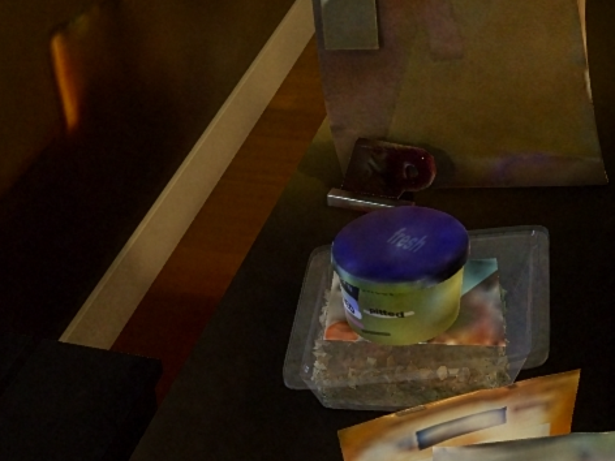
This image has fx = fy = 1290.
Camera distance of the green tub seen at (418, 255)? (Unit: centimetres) 90.3 centimeters
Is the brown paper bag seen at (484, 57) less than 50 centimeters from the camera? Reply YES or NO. NO
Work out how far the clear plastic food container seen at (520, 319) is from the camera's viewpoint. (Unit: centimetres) 93.7 centimeters
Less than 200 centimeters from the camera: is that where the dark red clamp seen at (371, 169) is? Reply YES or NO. YES
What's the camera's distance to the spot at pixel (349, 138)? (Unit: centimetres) 115.3 centimeters
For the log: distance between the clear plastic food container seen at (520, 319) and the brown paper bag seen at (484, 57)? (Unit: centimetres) 24.0 centimeters
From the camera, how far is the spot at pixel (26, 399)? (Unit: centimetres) 144.3 centimeters
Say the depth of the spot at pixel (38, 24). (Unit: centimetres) 183.8 centimeters
